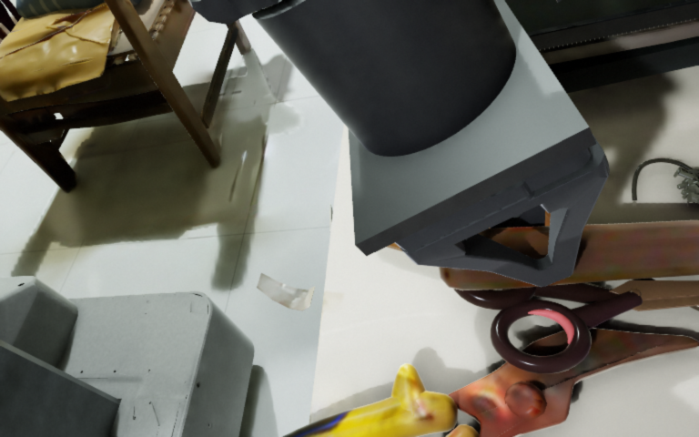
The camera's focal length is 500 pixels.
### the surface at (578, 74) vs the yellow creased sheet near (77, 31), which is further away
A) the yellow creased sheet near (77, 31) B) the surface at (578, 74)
A

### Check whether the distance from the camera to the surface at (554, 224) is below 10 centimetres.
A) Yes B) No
B

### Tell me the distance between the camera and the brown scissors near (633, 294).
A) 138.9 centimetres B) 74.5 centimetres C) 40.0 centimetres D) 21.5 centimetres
D

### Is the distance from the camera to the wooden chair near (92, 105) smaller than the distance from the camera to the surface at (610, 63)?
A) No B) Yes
A

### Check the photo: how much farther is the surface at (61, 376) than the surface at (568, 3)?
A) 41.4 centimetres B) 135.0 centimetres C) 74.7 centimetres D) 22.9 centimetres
A

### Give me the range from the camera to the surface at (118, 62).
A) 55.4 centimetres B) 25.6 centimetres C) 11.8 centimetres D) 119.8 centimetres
D

